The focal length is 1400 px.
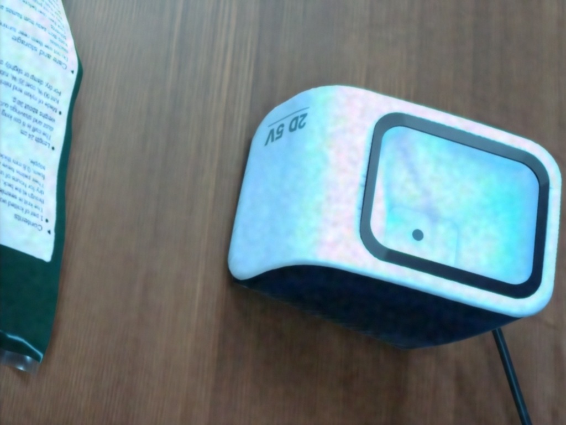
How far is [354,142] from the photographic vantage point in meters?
0.595

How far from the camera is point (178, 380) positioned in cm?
57.6

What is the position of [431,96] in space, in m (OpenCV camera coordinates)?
(0.077, -0.060, 0.724)

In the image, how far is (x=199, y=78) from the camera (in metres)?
0.635

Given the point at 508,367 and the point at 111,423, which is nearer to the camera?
the point at 111,423

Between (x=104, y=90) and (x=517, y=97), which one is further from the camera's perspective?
(x=517, y=97)

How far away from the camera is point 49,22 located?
563 mm

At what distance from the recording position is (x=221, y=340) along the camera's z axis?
0.596 meters

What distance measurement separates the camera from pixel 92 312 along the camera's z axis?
1.845ft

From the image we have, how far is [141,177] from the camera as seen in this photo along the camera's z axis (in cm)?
59.8

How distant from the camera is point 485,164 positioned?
619mm

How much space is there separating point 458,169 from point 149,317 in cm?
15.3

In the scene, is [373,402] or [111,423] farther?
[373,402]

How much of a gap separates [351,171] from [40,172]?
5.10 inches

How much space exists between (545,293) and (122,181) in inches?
7.24

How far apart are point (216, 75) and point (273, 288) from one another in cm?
10.8

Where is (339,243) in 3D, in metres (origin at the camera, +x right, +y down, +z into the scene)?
(0.023, 0.013, 0.571)
